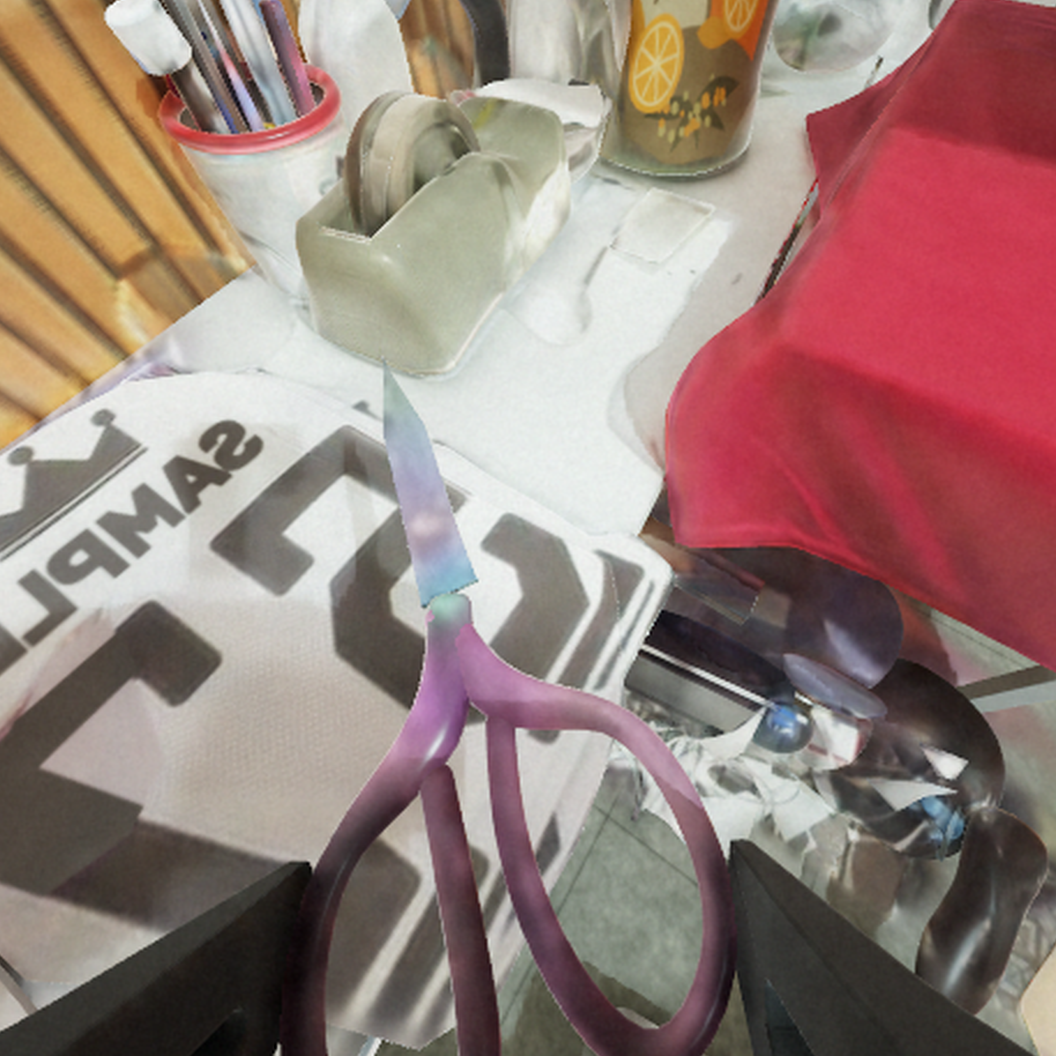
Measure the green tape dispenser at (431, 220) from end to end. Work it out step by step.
Actual size ≈ 19.1 cm
Edge pixels: (353, 351), (505, 99)
Size in pixels = √((505 - 353)² + (351 - 99)²) = 294 px
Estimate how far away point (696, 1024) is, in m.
0.064
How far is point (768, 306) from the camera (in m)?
0.215
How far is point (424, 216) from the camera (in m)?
0.244
